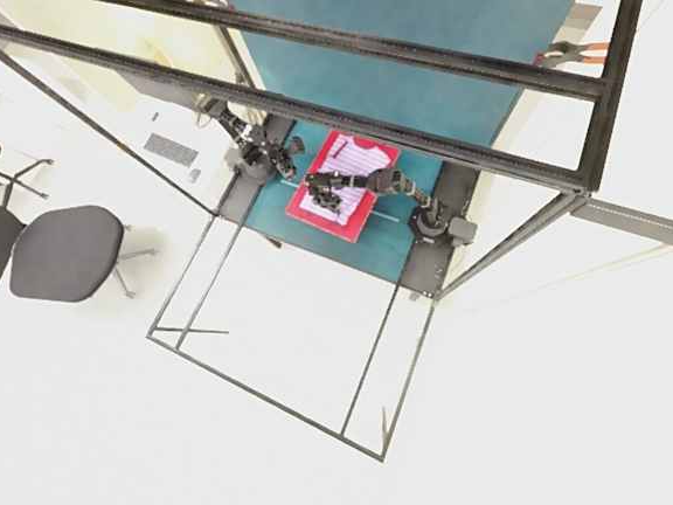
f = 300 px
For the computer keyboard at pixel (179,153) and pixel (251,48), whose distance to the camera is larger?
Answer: computer keyboard at pixel (179,153)
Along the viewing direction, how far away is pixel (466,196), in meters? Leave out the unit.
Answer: 1.4
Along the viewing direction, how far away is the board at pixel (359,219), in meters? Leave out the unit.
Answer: 1.4
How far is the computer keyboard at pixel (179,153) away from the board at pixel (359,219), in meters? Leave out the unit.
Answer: 1.2
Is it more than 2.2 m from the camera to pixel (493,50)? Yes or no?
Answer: no
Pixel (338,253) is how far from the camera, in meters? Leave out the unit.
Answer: 1.4
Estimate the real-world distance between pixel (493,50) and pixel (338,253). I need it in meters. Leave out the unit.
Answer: 0.9
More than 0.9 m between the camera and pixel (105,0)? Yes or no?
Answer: no
